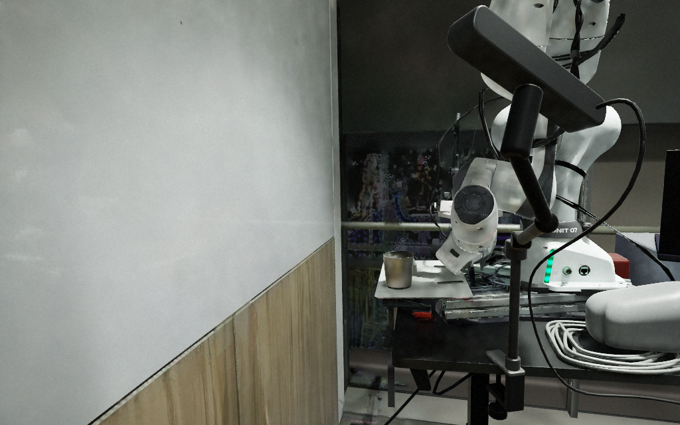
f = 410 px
- How much distance separates the camera from the white rounded block at (x=637, y=318)? (Unit: centimeters) Return JSON.
- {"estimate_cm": 67.2}
- How much distance separates the camera from the metal cup at (x=396, y=275)? (Unit: centimeters) Return JSON.
- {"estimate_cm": 89.0}
- How far is the white cable coil at (x=595, y=364) located from the surface at (x=14, y=355)? (Unit: centimeters) Return JSON.
- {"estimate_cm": 78.7}
- 93 centimeters — is the surface at (x=139, y=143) closer than that to the camera? Return JSON.
- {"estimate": true}
- If you measured from the camera, how much farther would the white cable coil at (x=595, y=364) be than the surface at (x=14, y=355)? (Unit: centimeters) Return JSON.
- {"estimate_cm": 21.3}
